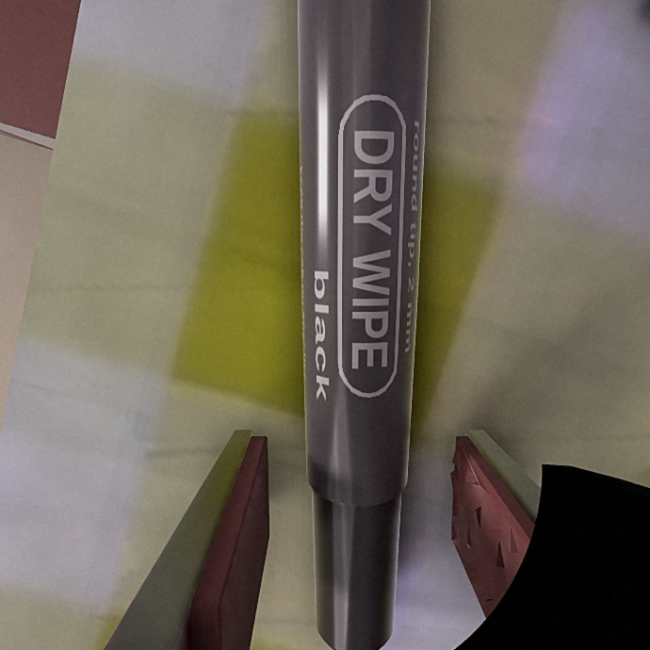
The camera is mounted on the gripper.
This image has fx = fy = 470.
A straight line from the spot at pixel (365, 380) to the black whiteboard marker seen at (374, 353) would be 4 millimeters long.
In camera coordinates, the black whiteboard marker seen at (374, 353) has a depth of 73 millimeters.
The 3D distance between the spot at pixel (379, 124) and the spot at pixel (9, 62) comes to 524 millimeters.
In camera coordinates, the spot at pixel (379, 124) has a depth of 67 millimeters.
The additional distance from the camera to the spot at pixel (365, 380), beyond the spot at pixel (621, 610), is 59 millimeters.
